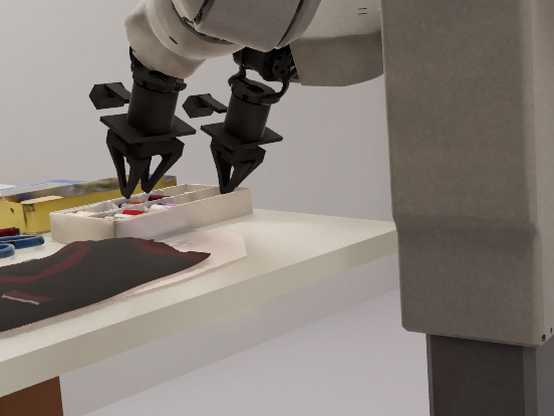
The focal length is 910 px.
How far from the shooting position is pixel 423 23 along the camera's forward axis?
36.05 inches

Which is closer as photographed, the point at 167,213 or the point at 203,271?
the point at 203,271

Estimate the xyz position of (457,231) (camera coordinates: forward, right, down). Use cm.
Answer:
(94.7, 18.5, 2.4)

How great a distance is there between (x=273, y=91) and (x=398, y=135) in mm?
328

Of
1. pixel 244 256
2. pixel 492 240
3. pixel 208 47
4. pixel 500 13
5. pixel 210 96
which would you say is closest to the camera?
pixel 208 47

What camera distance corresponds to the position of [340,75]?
118.4 centimetres

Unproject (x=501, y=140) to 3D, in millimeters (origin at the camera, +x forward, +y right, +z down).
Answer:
(895, 218, -66)

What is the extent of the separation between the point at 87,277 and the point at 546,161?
47.5 centimetres

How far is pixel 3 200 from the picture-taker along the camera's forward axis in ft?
4.289

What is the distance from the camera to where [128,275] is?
0.923 m

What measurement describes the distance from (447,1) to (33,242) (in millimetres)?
583

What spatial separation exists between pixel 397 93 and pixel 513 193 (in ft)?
0.508

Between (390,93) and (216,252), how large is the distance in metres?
0.266

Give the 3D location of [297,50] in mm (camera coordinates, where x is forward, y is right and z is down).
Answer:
(1157, 26, -200)

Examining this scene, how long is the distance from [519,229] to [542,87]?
0.461 feet

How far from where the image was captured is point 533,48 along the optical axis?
87.3 centimetres

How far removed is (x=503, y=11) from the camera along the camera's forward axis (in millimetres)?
869

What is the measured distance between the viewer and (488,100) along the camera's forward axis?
0.894 meters

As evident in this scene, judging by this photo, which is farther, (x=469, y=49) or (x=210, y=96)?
(x=210, y=96)

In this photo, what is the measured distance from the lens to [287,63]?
119.7 cm

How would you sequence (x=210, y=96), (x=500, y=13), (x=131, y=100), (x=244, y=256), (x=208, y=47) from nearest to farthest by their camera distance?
(x=208, y=47) < (x=500, y=13) < (x=244, y=256) < (x=131, y=100) < (x=210, y=96)

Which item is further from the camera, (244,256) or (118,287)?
(244,256)

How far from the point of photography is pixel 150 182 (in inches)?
46.02
